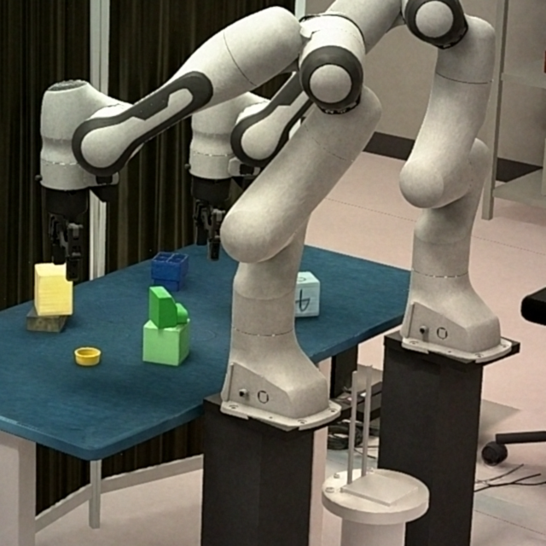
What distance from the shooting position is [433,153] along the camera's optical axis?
3.95m

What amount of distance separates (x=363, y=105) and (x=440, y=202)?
476mm

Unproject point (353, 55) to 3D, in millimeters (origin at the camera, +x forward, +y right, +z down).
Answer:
(3460, 131, -355)

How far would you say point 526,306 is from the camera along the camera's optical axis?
521.6cm

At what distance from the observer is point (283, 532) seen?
3.83 meters

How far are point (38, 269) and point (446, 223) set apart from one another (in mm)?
793

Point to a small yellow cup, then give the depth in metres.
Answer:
(84, 357), 3.952 metres

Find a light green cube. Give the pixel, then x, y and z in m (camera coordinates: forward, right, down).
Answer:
(159,351), at (3.974, -0.213, 0.146)

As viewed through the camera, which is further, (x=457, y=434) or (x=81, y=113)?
(x=457, y=434)

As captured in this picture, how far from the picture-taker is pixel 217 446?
3.80m

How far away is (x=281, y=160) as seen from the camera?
3606 mm

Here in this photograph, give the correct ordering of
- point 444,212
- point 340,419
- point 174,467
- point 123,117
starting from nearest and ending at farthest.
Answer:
point 123,117 < point 340,419 < point 444,212 < point 174,467

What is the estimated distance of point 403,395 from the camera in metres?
4.14

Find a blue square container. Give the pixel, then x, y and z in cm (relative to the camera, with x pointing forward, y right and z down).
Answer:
(167,264), at (436.7, -21.6, -1.7)

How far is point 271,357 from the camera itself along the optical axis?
3.70 metres

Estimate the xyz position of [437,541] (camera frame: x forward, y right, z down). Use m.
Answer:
(4.200, 0.324, 0.530)

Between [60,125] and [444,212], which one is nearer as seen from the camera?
[60,125]

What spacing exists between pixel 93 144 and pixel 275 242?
0.35m

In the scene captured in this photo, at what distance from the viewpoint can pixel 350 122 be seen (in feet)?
11.61

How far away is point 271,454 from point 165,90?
693 millimetres

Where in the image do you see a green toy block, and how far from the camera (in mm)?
(166,308), 3947 mm
